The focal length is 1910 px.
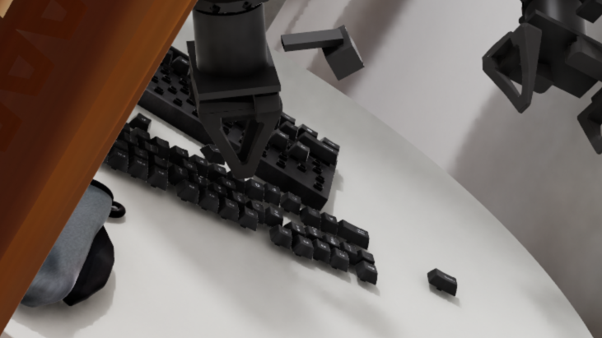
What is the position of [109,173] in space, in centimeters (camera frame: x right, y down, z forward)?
(-15.2, 0.3, 151.6)

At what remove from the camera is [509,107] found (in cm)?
235.7

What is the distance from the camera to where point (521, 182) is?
2.218 m

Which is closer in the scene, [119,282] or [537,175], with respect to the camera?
[119,282]

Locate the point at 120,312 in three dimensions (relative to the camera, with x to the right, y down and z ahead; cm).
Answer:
(-12.6, 10.1, 133.7)

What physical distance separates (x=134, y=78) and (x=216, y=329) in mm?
436

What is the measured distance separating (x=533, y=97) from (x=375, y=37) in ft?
2.351

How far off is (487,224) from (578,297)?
0.145 metres

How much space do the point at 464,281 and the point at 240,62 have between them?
13.78 inches

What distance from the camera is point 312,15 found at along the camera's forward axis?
11.126ft

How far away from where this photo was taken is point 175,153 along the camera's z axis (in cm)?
158.4

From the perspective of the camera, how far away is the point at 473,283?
5.695 ft

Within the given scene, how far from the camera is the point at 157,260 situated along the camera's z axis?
1.435 meters

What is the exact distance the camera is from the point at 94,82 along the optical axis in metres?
0.977

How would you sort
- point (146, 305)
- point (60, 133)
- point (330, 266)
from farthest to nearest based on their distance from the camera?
point (330, 266), point (146, 305), point (60, 133)

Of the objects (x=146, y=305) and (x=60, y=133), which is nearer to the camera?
(x=60, y=133)

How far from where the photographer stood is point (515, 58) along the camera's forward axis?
5.710ft

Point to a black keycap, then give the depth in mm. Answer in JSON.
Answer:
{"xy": [350, 237], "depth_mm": 1647}
